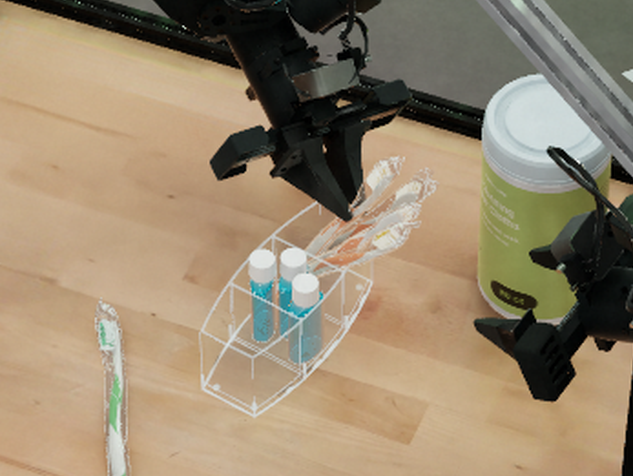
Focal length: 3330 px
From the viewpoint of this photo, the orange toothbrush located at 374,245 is 2.74 metres away.
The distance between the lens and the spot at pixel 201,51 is 3.08 metres.
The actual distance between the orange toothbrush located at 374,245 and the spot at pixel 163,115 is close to 0.36 metres.
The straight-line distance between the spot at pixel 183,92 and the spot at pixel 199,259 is 0.21 metres.
